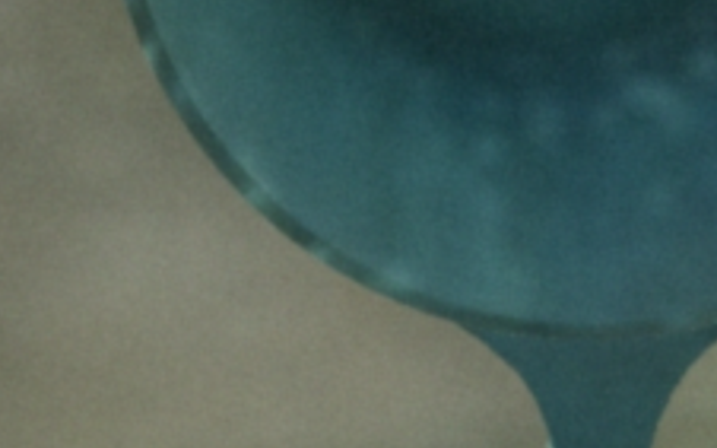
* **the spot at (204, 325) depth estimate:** 0.250m.
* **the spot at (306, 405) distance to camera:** 0.253m.
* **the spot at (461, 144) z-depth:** 0.219m.
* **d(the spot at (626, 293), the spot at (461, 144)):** 0.039m.
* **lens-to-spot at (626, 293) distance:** 0.189m.
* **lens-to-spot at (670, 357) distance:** 0.185m.
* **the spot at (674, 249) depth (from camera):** 0.196m.
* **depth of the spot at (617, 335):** 0.183m.
